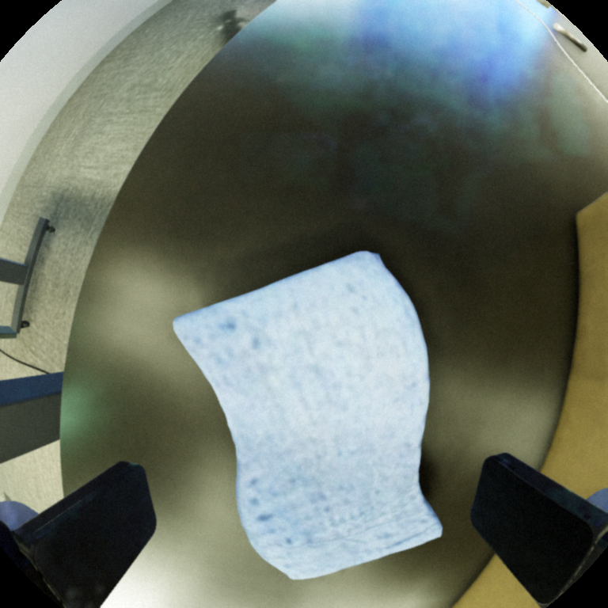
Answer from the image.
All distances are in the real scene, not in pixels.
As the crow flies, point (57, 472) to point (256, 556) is 63.1 inches.
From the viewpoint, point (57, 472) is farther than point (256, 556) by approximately 26.4 inches.
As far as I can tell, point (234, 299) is 2.9 inches from the camera.
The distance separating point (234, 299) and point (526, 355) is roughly 4.9 inches.
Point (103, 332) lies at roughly 3.7 inches from the camera.
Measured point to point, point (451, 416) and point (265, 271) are 3.7 inches apart.
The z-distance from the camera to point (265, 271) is 3.8 inches.
